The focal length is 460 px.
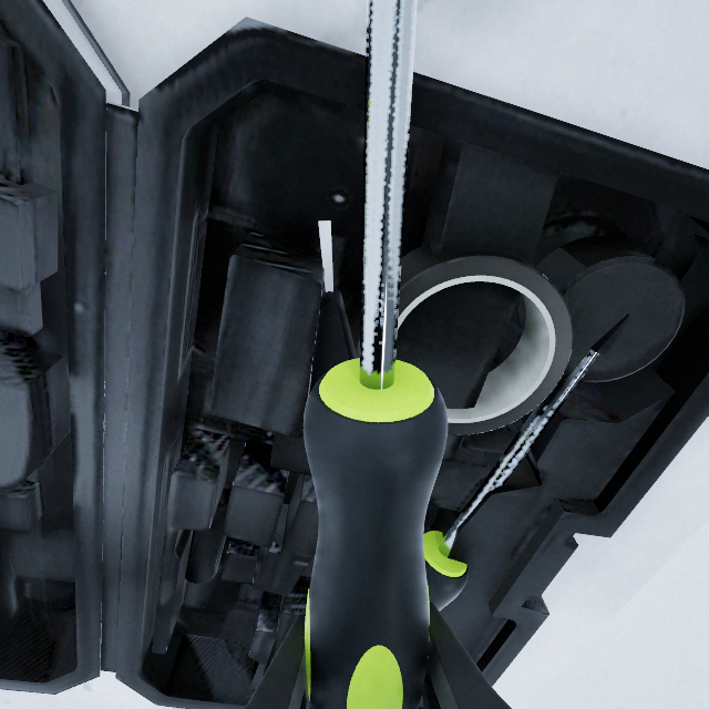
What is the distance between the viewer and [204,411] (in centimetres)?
15.7

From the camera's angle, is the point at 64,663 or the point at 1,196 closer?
the point at 1,196

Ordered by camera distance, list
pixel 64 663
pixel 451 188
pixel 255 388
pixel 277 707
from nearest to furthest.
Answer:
pixel 277 707
pixel 451 188
pixel 255 388
pixel 64 663

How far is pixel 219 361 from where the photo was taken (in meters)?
0.121

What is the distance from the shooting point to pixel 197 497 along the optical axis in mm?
146

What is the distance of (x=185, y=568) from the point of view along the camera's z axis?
183 millimetres

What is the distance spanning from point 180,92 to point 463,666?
12.1 centimetres

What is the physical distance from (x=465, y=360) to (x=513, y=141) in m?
0.053

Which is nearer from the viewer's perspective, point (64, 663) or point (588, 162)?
point (588, 162)

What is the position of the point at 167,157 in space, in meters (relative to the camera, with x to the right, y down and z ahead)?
(-0.037, -0.039, 0.093)

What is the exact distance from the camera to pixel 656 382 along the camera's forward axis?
0.435 feet

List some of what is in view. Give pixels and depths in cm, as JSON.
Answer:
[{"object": "black tape roll", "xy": [527, 376], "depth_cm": 12.4}]

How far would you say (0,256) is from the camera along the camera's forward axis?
0.113 meters

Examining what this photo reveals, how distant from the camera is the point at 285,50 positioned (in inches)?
3.31

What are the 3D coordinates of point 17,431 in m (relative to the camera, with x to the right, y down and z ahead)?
(-0.100, 0.023, 0.137)

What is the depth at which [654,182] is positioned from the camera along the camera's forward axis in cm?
9.5

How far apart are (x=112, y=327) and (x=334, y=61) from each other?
77 millimetres

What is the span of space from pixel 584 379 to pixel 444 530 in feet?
0.248
